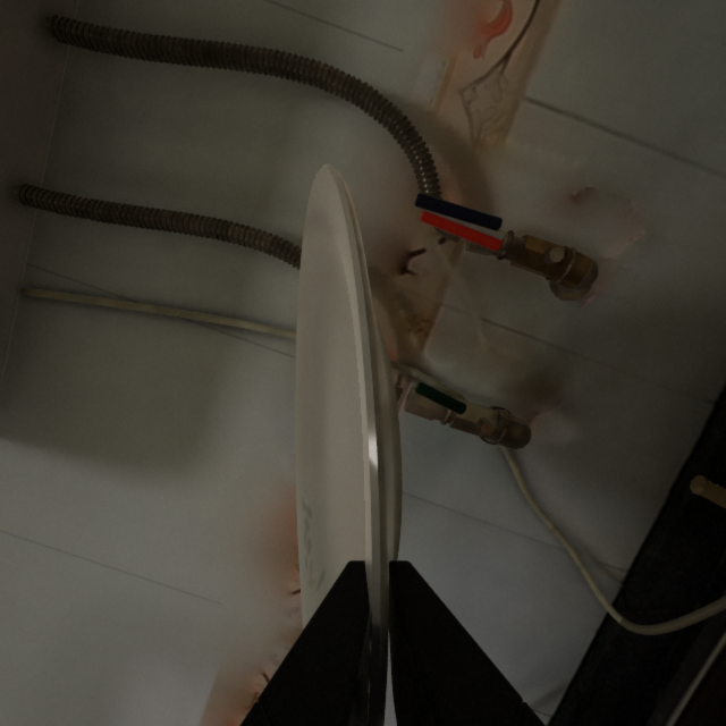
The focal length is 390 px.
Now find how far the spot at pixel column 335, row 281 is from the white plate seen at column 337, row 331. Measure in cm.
Roughly 2.2 centimeters in a straight line.
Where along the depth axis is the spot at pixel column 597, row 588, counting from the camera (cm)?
The depth is 40.7 centimeters.
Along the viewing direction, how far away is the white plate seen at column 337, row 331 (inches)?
6.5 inches.
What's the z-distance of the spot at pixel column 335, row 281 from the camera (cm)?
Approximately 15.5 centimeters.
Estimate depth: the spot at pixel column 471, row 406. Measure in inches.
Around 13.8 inches.
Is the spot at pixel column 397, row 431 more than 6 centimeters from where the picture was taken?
Yes
